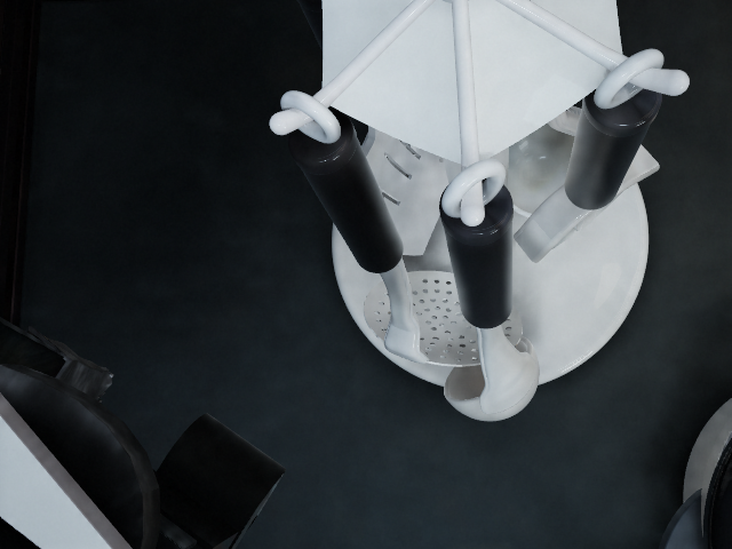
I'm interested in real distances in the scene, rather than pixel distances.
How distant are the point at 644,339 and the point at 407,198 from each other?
0.386 feet

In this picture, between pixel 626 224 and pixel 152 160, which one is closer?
pixel 626 224

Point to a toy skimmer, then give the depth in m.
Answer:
(323, 144), 0.138 m

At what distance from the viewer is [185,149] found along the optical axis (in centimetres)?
34.8

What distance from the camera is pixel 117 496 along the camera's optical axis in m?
0.091

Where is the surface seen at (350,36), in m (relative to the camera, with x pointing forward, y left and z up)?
(0.131, 0.003, 0.045)

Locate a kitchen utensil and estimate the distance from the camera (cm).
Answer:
(599, 178), 15.7 cm

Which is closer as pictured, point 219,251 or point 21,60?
point 219,251

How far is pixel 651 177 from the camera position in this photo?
0.308 metres

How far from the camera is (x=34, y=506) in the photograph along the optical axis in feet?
0.275

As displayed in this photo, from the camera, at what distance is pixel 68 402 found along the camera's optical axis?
0.094 metres

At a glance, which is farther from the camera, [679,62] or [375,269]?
[679,62]

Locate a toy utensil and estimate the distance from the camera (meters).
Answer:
[499, 384], 0.229 meters

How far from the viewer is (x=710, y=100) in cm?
31.0

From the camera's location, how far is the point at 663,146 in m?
0.309

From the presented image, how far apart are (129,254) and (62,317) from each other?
0.149 feet

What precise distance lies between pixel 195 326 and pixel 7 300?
0.098m

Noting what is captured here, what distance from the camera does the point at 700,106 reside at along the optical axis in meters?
0.310

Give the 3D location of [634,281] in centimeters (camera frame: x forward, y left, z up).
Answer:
(29.1, -11.2, -0.3)

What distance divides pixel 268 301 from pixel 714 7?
24.5 centimetres
